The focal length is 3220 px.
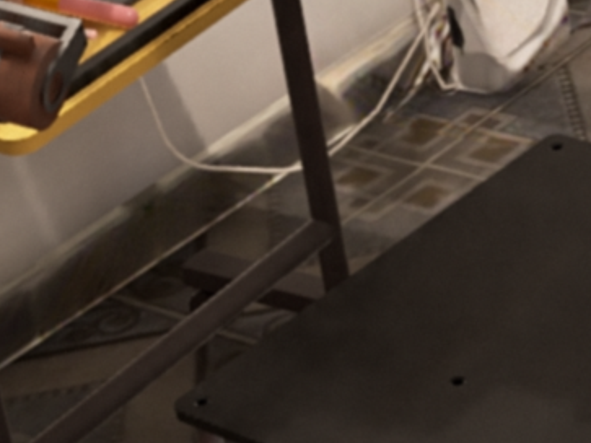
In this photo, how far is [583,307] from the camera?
8.140 ft

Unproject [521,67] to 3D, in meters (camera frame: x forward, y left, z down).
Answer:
(3.660, -0.255, -0.174)

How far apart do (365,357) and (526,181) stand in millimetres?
272

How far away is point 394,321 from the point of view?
250.6 centimetres

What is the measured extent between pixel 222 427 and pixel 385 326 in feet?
0.55

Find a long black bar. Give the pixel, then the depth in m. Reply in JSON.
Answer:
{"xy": [96, 70], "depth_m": 2.535}

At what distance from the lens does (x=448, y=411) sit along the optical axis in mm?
2387

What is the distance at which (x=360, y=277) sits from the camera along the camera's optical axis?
2571 mm

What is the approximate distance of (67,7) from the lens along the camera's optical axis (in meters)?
2.63

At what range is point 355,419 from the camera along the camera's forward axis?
7.864ft

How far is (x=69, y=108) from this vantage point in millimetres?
2506

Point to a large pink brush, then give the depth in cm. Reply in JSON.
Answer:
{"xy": [72, 4], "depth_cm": 262.8}

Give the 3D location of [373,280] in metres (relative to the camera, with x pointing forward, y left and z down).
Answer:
(2.564, -0.062, 0.047)

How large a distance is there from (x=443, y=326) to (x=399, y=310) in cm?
4.6

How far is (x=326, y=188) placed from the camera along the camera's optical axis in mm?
3097
